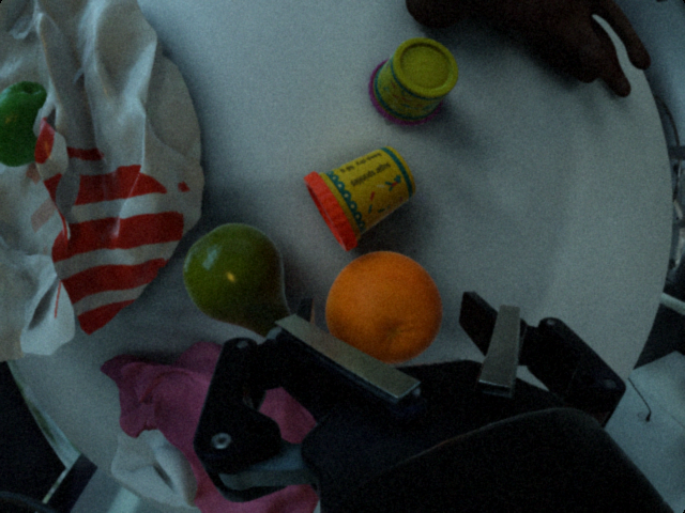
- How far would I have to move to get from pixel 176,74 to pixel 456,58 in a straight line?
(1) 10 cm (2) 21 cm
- (2)
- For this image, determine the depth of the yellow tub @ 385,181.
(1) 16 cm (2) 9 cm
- (1)
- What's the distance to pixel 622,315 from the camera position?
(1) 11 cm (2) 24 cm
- (2)
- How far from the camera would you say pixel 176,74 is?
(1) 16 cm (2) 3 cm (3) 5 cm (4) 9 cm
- (1)
